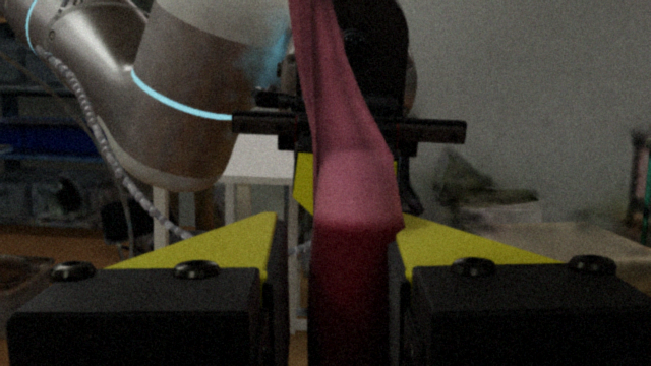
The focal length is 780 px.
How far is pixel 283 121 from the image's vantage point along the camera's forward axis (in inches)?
17.64

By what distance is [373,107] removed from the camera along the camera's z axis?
0.454 meters

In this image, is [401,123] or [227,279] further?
[401,123]

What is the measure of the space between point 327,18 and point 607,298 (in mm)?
64

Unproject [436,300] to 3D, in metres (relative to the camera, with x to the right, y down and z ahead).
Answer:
(0.010, 0.010, 0.068)

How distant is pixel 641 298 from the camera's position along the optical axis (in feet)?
0.219

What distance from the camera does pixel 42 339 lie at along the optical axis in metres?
0.065

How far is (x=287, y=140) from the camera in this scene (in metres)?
0.463

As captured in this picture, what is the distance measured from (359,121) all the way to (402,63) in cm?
35.4

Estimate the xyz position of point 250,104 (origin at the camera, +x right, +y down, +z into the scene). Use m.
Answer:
(-0.061, -0.064, 0.637)

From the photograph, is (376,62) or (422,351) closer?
(422,351)

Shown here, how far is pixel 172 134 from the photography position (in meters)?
0.615

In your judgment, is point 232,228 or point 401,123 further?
point 401,123

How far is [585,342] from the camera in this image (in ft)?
0.215

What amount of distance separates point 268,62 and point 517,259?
555 mm

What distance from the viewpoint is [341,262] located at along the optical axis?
94 millimetres

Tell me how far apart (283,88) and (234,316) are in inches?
19.72
